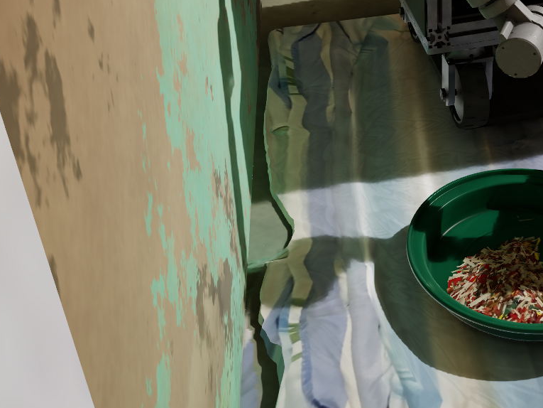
For this photo, is pixel [374, 140] or the green round container @ [432, 240] closer to the camera? Tell me briefly. -> The green round container @ [432, 240] is closest.
Depth of pixel [510, 258] from the viewer? I need it in m. Tell me briefly. -> Depth: 1.54 metres.
the depth at pixel [283, 40]? I need it in m. Tell me briefly. -> 2.17 metres, roughly.
Which one is more distant from the lens: pixel [343, 192] or pixel [62, 94]? Tell me briefly. -> That would be pixel [343, 192].
